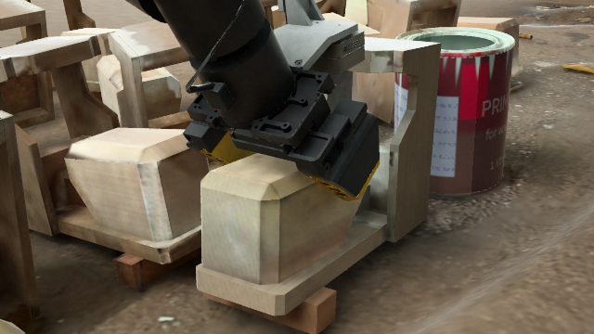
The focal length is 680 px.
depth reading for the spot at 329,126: 18 in
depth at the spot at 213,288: 19 in
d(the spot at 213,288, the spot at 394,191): 7 in
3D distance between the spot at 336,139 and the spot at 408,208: 7 in
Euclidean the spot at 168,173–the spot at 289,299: 6 in
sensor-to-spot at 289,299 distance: 18 in
